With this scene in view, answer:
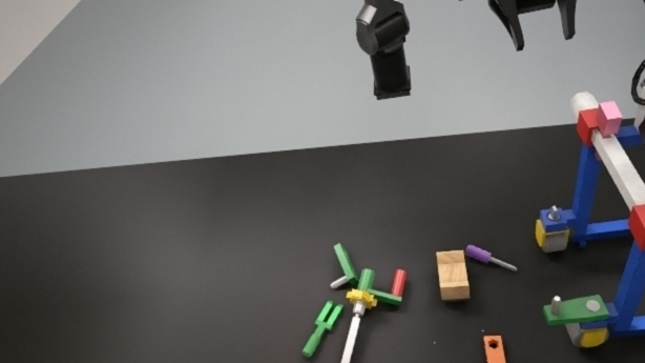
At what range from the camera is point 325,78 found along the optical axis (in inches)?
98.26

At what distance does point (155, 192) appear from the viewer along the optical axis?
97.2 cm

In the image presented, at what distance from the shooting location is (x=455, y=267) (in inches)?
26.03

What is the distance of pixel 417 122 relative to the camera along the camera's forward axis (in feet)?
6.844

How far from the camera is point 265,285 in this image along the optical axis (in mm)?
750

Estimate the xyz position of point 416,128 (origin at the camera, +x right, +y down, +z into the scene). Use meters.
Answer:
(0.393, -0.220, 2.060)

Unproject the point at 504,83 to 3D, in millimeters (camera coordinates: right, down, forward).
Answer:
(788, -422, 2127)

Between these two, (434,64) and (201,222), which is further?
(434,64)

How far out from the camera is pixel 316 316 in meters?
0.691

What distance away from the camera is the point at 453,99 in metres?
2.136

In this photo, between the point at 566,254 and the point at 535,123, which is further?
the point at 535,123

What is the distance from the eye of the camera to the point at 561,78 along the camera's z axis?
2.061m

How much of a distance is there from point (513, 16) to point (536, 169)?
0.310 metres

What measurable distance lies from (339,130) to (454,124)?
48.9 cm

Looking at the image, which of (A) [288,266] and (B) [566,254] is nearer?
(B) [566,254]

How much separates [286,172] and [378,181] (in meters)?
0.181

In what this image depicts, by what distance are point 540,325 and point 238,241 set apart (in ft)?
1.543
